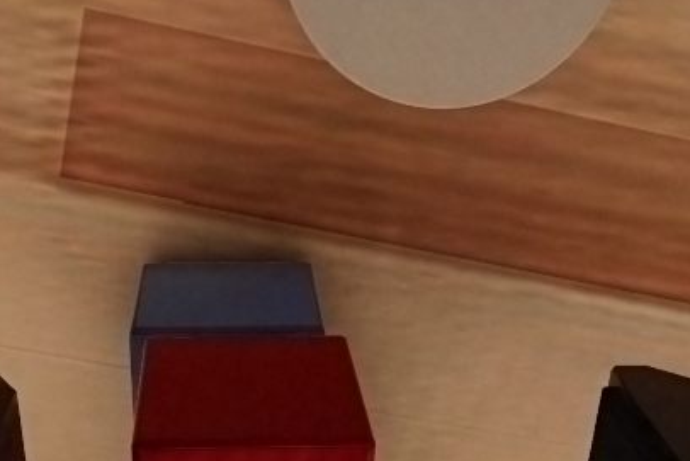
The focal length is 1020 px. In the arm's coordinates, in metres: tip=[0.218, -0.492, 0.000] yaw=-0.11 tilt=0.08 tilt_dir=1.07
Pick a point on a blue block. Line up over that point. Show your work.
Blue block: at (245, 300)
Going straight down, the gripper lands at: (270, 193)
Offset right in the image ≈ -0.005 m
Offset up in the image ≈ -0.012 m
Image right, in the arm's axes = (cos(yaw), sin(yaw)) = (cos(-0.11), sin(-0.11)) = (0.994, -0.110)
Image up, in the arm's axes = (-sin(yaw), cos(yaw)) = (0.110, 0.994)
Move = offset right * image right + offset up * image up = -0.005 * (0.994, -0.110) + (-0.012) * (0.110, 0.994) = (-0.006, -0.011) m
Goal = tip + move = (0.218, -0.492) + (-0.006, -0.011) = (0.212, -0.503) m
Length of the move = sqrt((-0.006)^2 + (-0.011)^2) = 0.013 m
Lined up already (within 0.02 m)? 0.013 < 0.02, so yes
